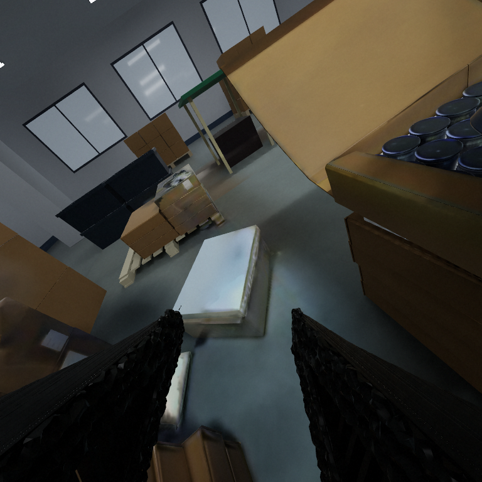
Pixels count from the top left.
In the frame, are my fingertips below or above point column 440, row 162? Below
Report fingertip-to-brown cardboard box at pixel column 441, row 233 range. 22.7 cm
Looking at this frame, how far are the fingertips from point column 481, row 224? 20.6 cm
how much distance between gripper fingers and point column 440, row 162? 29.5 cm
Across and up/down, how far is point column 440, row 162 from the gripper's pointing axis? Right: 23.1 cm; up: 8.0 cm
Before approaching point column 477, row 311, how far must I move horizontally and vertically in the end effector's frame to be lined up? Right: 30.2 cm; down: 9.7 cm
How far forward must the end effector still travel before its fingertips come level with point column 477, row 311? 13.3 cm
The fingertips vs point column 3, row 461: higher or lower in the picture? Higher
